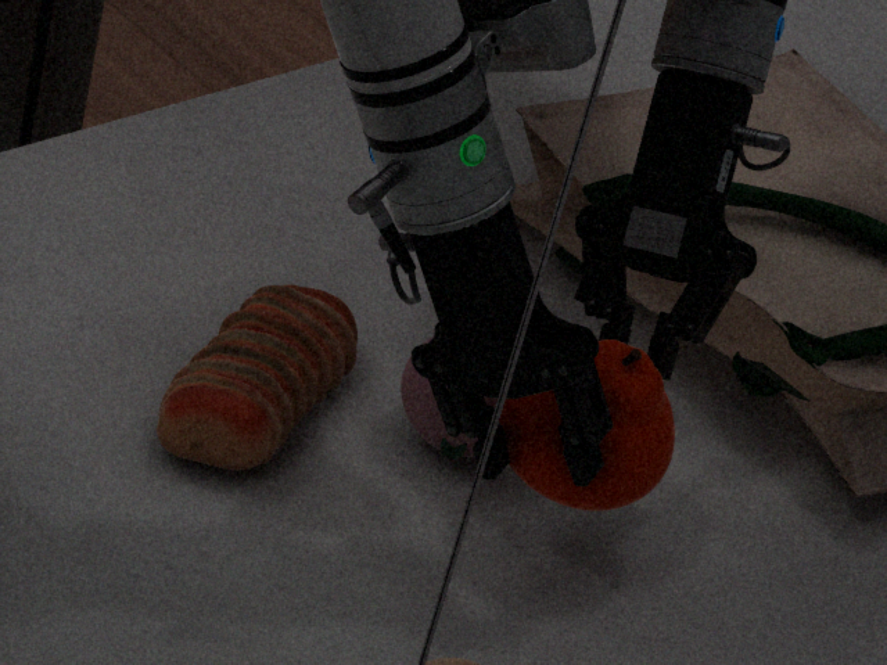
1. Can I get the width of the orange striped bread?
0.06 m
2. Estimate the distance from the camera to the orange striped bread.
1.50 m
